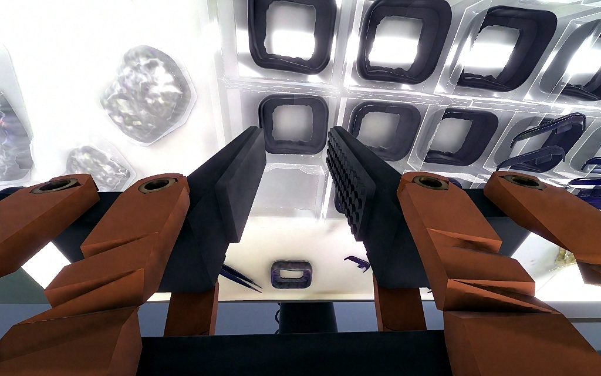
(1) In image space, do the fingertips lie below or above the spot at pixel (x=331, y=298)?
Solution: above
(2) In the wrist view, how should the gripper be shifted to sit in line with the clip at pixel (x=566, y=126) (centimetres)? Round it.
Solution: right 19 cm; up 0 cm
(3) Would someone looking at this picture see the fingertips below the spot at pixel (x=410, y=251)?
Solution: no
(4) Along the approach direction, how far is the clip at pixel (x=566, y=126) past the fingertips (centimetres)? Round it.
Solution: 3 cm
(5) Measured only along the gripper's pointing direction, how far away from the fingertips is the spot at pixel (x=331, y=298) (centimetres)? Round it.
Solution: 6 cm
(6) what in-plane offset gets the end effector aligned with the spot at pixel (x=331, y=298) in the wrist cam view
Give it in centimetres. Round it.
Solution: right 5 cm; down 26 cm
